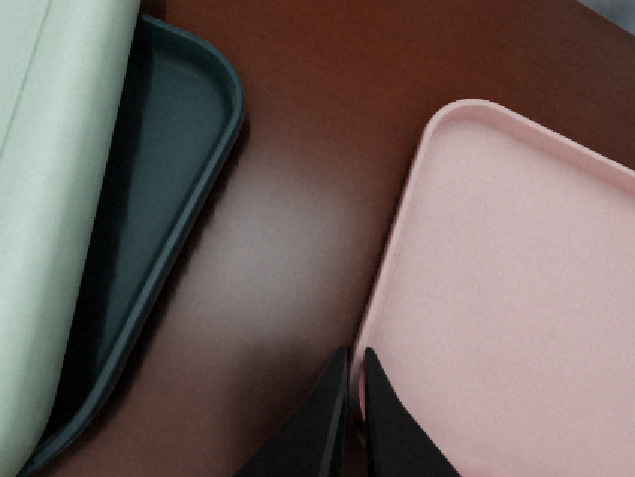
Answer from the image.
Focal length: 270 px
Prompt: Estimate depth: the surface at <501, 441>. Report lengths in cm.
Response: That's 10.7 cm.

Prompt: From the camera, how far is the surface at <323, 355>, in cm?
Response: 10.9 cm, roughly.

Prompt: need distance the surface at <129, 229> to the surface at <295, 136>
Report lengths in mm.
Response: About 80 mm.

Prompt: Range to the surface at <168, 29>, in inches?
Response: About 4.6 in.

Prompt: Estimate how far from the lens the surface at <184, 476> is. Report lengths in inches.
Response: Roughly 3.7 in.

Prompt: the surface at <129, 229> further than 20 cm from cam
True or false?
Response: false

